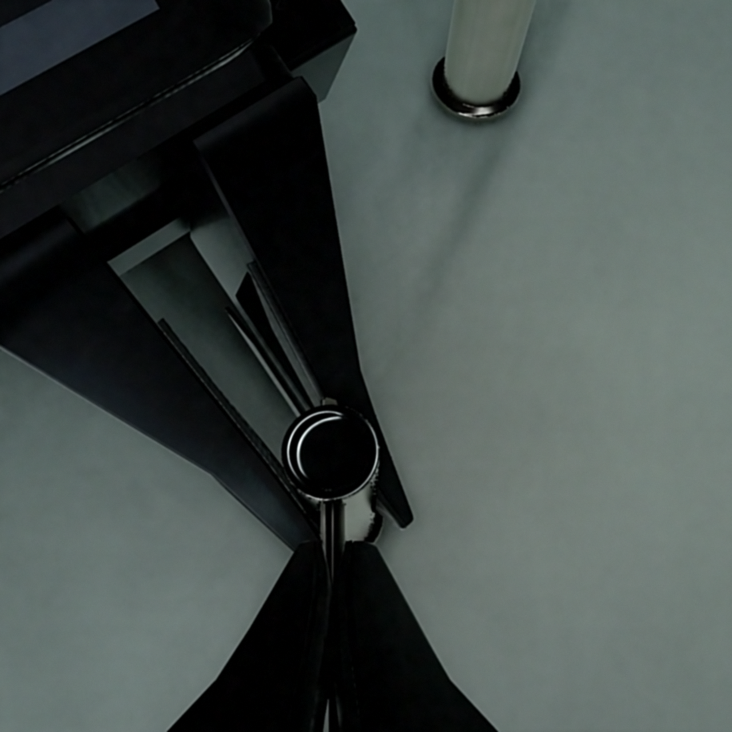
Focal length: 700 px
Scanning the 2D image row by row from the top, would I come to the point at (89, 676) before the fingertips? No
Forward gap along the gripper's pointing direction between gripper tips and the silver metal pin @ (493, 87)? 129 mm
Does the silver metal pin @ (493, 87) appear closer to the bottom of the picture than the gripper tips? No
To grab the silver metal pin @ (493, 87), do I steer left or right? Right
